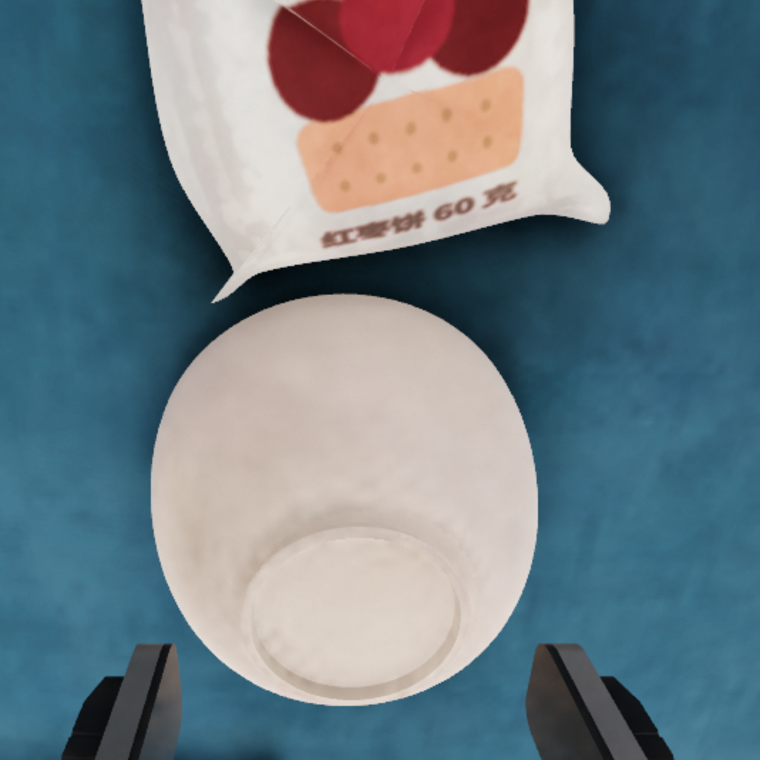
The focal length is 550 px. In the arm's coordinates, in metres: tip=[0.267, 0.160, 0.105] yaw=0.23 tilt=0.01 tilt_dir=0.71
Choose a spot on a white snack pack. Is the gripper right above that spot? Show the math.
White snack pack: pixel (310, 155)
Spot straight below the gripper: (347, 606)
Gap right in the picture ≈ -0.008 m
Gap up in the picture ≈ 0.096 m
Picture right, in the arm's axes = (cos(yaw), sin(yaw)) = (cos(0.23), sin(0.23)) = (0.974, 0.228)
Picture up, in the arm's axes = (-sin(yaw), cos(yaw)) = (-0.228, 0.974)
Move = gap right * picture right + gap up * picture up = -0.008 * (0.974, 0.228) + 0.096 * (-0.228, 0.974) = (-0.030, 0.092) m
Target = tip + move = (0.267, 0.160) + (-0.030, 0.092) = (0.237, 0.252) m
Distance to move = sqrt((-0.030)^2 + 0.092^2) = 0.097 m
Lined up (within 0.02 m)? 0.097 >= 0.02, so no
